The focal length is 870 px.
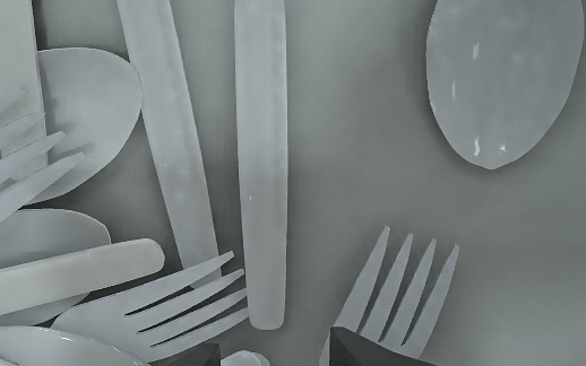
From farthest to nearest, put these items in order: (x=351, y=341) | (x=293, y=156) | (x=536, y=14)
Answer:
(x=293, y=156)
(x=536, y=14)
(x=351, y=341)

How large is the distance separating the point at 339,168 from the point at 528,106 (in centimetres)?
4.6

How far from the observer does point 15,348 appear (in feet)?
0.734

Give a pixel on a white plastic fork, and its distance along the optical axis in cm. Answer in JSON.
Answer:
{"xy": [104, 313], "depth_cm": 22.2}

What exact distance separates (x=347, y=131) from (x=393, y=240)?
1.34 inches

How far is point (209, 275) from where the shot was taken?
0.223 m

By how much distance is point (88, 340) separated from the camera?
225mm

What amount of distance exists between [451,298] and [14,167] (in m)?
0.116

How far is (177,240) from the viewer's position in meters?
0.216

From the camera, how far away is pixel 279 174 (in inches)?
7.98

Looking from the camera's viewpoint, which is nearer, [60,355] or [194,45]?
[194,45]

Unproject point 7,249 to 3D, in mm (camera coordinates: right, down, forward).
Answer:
(-73, 17, 221)

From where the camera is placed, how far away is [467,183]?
213 mm

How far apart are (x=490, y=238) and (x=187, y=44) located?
9.1 centimetres

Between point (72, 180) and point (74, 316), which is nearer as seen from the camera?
point (72, 180)

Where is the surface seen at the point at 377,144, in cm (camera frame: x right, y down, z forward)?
(2.0, -0.9, 20.7)

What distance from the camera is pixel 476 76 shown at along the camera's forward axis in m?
0.195

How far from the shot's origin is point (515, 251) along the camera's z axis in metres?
0.224
